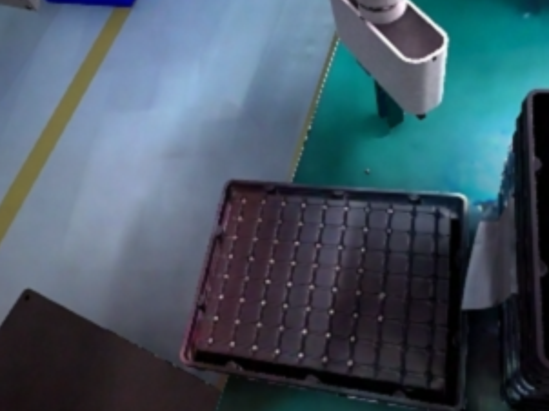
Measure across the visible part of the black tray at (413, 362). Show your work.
Physical span ≈ 22.4 cm
Edge pixels: (322, 392), (338, 185)
Span in the image = √((338 - 322)² + (392 - 185)²) = 208 px
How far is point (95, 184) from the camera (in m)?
1.663
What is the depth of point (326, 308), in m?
0.565
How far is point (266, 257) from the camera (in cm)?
60.9
